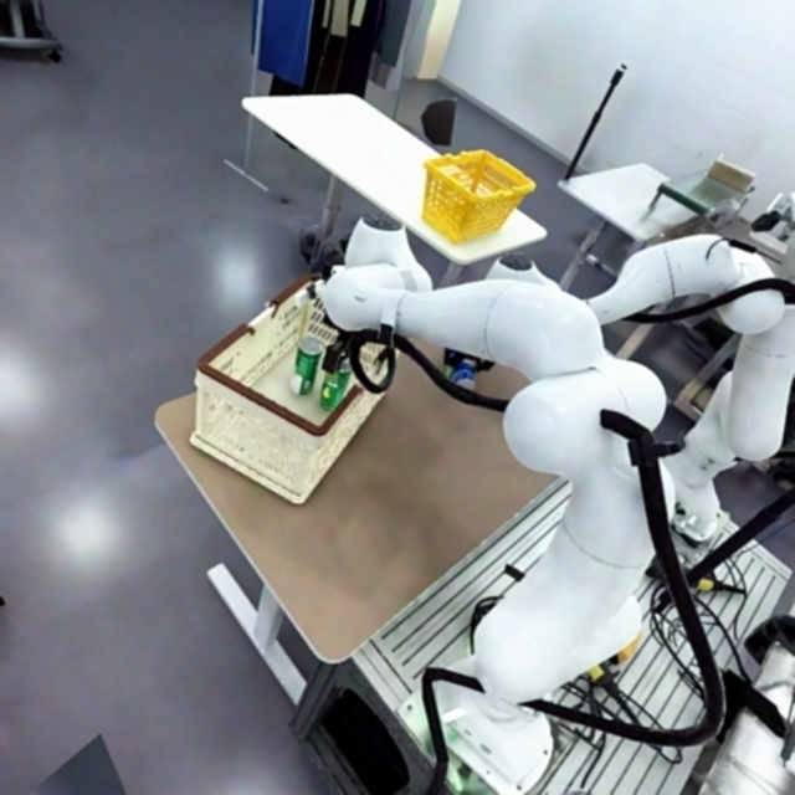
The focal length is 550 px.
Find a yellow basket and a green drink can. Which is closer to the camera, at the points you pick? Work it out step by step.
Yellow basket: pixel (465, 215), depth: about 177.8 cm
Green drink can: pixel (307, 359), depth: about 113.2 cm
Comparison: 113.2 < 177.8
Answer: green drink can
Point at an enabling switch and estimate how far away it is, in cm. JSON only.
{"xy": [599, 672], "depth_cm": 106.5}
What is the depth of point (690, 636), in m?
0.562
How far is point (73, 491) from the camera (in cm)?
185.5
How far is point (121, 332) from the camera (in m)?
2.386
